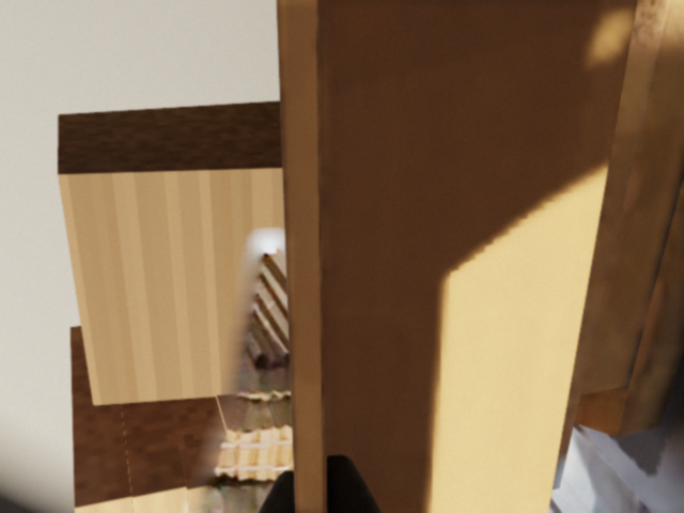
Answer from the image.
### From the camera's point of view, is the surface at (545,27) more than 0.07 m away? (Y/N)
Y

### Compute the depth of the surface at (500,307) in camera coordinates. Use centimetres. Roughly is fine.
13 cm

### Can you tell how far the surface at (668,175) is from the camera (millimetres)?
280 mm

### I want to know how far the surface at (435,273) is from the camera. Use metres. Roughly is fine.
0.12 m

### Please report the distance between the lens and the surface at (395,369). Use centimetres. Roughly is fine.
13 cm

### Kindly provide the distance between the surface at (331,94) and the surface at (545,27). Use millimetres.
31 mm

